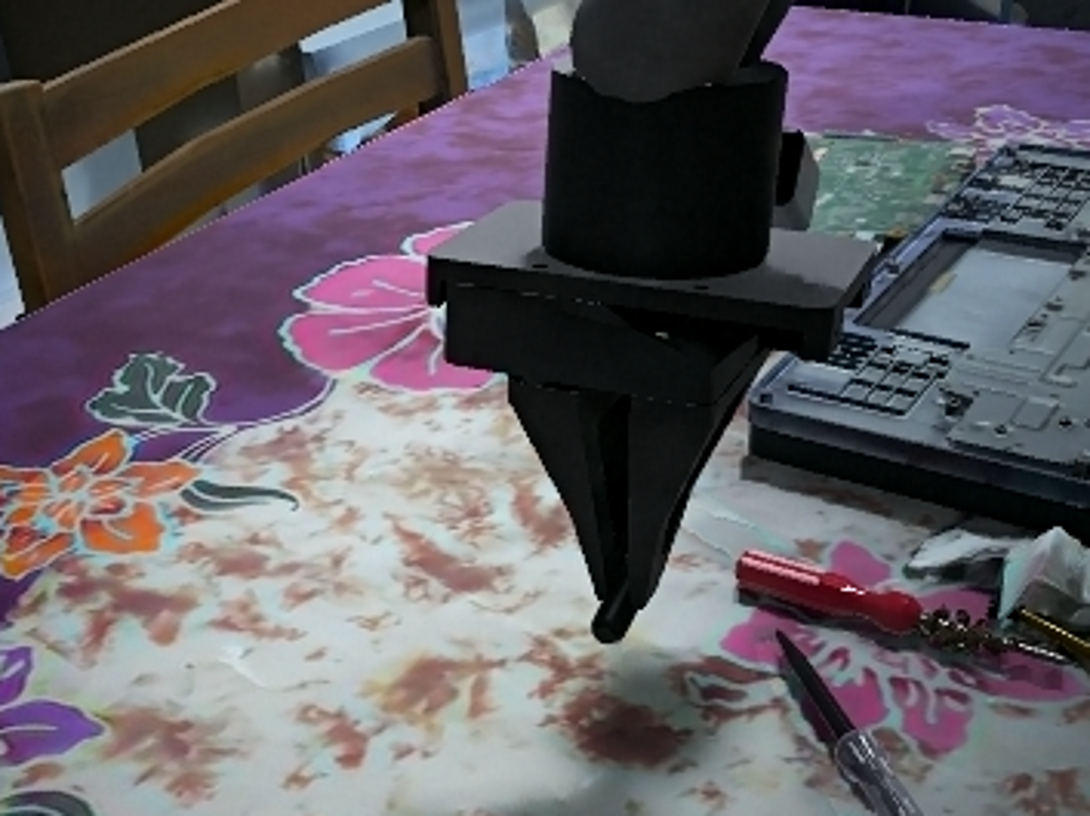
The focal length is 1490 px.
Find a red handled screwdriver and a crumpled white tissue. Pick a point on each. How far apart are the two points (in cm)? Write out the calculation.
Red handled screwdriver: pixel (802, 577), depth ~ 48.3 cm
Crumpled white tissue: pixel (1023, 565), depth ~ 47.1 cm
Gap in the image plane ~ 6.7 cm
Depth gap = 48.3 - 47.1 = 1.2 cm
Distance = sqrt(gap in the image plane**2 + depth gap**2) = sqrt(6.7**2 + 1.2**2) = 6.8 cm
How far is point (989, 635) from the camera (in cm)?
45.6
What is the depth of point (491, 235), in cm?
39.0
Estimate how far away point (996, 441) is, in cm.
51.5
